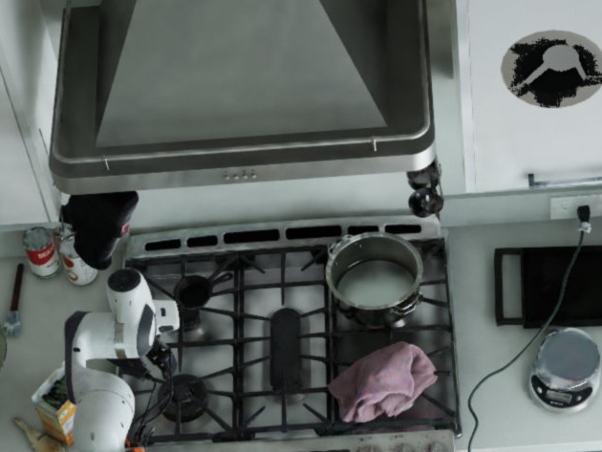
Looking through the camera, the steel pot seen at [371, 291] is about 4.4 metres away.
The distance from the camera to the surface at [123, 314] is 3.9 metres.
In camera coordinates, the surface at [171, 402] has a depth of 4.3 metres.
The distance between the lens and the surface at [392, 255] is 4.5 metres.
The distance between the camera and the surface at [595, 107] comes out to 3.8 metres.
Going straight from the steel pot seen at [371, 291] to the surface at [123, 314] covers 0.8 metres.
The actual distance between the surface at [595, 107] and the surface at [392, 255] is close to 0.8 metres.
